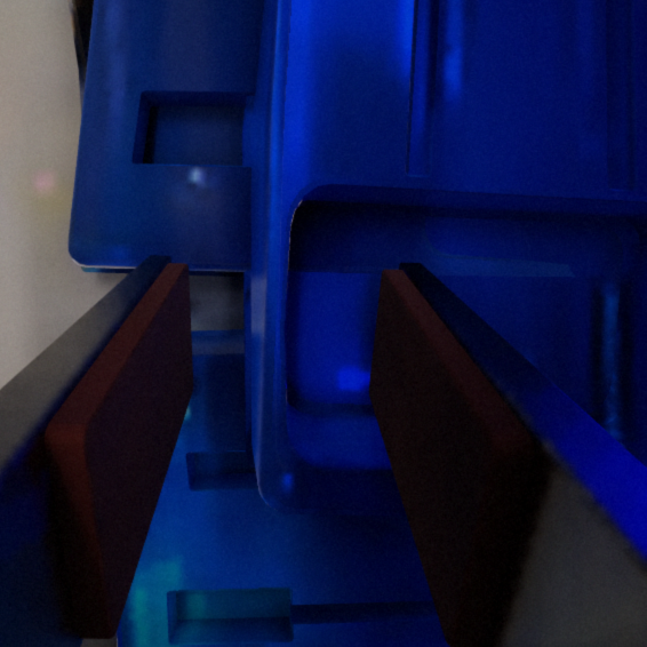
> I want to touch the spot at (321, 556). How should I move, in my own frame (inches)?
Right 0.4 inches, down 2.7 inches, forward 0.6 inches.
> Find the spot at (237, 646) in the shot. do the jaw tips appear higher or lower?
Higher.
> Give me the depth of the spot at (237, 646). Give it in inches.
Approximately 4.6 inches.
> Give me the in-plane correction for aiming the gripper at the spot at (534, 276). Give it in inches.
Right 2.2 inches, up 0.0 inches.
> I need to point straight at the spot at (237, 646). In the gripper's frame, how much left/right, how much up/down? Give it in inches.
Left 0.4 inches, down 3.6 inches.
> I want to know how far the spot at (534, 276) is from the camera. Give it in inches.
Approximately 4.0 inches.
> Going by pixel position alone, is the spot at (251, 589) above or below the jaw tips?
Below.
